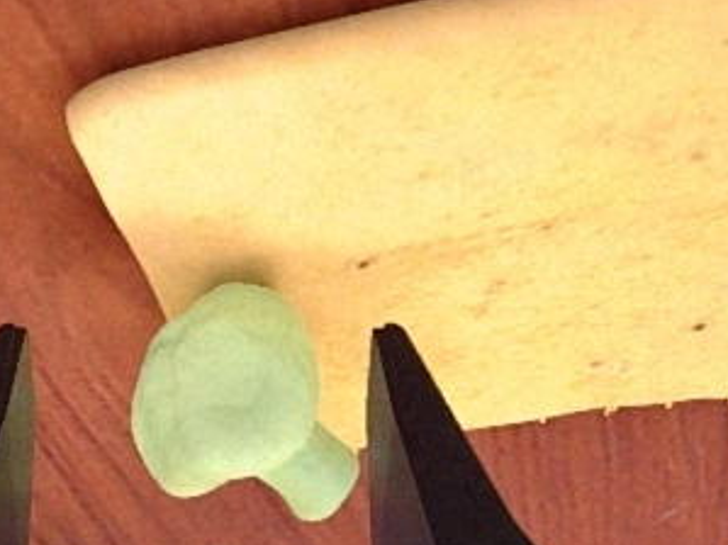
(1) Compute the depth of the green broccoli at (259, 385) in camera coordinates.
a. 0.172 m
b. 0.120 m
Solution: a. 0.172 m
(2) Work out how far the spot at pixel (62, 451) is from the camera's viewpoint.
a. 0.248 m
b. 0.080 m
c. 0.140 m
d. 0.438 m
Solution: a. 0.248 m
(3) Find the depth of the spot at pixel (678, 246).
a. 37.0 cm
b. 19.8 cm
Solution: b. 19.8 cm
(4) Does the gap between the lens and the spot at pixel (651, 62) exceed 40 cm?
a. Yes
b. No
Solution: b. No
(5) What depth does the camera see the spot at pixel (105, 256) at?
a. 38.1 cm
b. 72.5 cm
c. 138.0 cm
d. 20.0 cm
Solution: d. 20.0 cm
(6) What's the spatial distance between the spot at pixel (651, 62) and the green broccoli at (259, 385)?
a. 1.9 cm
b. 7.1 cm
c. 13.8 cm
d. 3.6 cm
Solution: b. 7.1 cm
